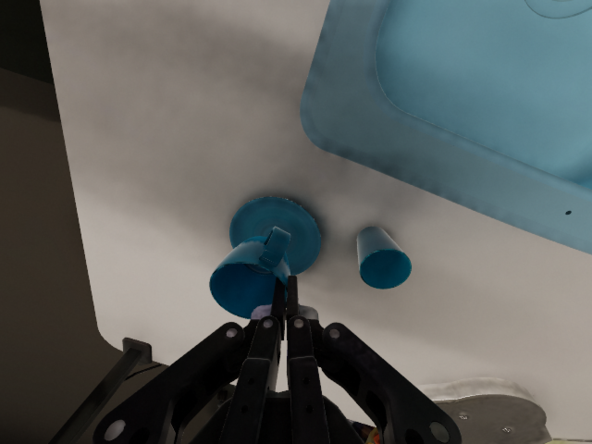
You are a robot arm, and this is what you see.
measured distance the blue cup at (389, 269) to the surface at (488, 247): 11.0cm
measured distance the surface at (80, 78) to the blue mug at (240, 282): 23.2cm
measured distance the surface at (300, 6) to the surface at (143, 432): 24.9cm
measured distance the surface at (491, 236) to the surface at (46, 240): 183.2cm
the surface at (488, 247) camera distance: 21.4cm
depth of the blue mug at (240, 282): 18.1cm
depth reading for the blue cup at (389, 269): 19.8cm
